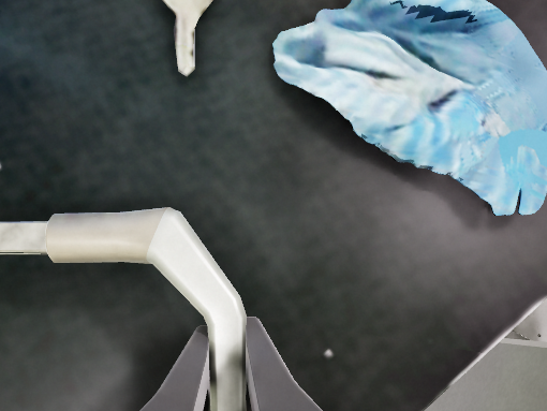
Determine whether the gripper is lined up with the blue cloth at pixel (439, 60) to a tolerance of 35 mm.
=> no
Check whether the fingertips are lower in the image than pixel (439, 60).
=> Yes.
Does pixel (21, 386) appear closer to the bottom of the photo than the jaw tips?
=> Yes.
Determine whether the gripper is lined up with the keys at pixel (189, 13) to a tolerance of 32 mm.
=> no
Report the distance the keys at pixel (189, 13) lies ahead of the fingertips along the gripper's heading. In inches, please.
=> Something like 3.5 in.
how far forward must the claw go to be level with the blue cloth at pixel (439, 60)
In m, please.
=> I'd say 0.079 m.
